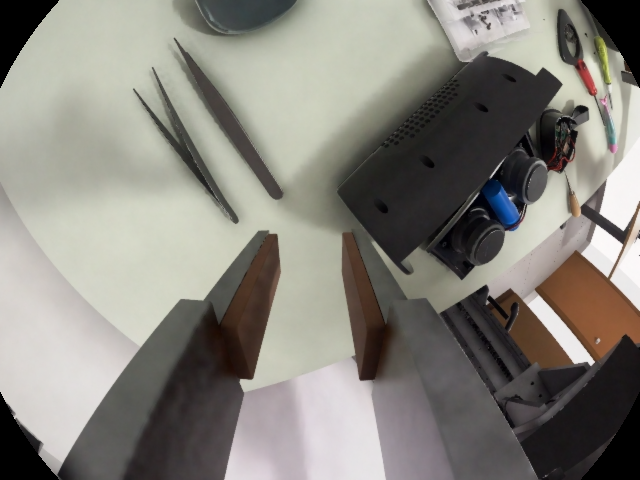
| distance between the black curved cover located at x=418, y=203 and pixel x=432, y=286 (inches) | 6.5 |
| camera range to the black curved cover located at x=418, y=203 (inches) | 4.4 |
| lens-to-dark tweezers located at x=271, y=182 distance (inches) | 6.0 |
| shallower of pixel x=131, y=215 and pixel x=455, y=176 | pixel x=455, y=176 |
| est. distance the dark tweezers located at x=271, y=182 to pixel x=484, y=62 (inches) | 6.6 |
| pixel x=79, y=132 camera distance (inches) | 4.0 |
